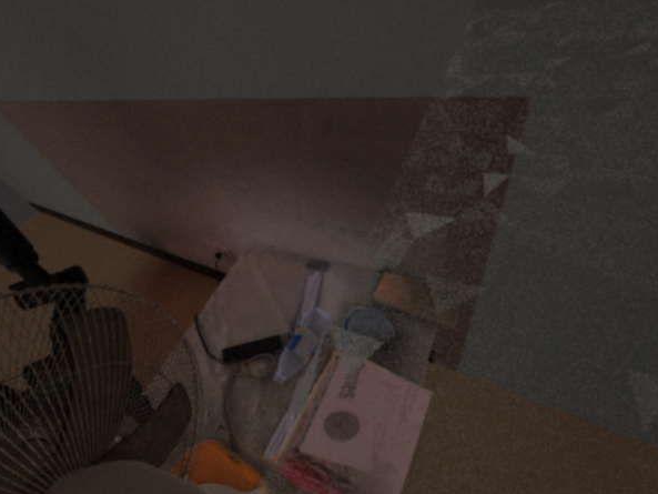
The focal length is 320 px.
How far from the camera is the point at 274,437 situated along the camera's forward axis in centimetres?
68.2

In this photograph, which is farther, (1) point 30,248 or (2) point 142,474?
(1) point 30,248

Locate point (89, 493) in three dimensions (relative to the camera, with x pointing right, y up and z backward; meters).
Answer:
(-0.231, -0.237, -0.285)

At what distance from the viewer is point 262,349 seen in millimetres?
806

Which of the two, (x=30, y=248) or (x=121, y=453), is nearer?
(x=121, y=453)

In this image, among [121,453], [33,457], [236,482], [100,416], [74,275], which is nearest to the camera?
[33,457]

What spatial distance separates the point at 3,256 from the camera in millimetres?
618

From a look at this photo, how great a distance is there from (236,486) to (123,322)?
0.406 m

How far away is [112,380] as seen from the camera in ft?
1.309

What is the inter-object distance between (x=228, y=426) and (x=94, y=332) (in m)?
0.447

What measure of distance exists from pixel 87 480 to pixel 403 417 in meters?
0.495

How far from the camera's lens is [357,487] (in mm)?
554

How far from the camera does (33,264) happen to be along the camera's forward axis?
26.47 inches

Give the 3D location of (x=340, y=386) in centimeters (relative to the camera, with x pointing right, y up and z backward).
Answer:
(1.7, -28.6, -66.4)

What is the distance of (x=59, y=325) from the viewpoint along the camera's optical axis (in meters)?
0.344

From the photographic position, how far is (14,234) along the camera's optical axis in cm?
62.4

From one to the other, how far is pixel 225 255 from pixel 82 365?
937 mm
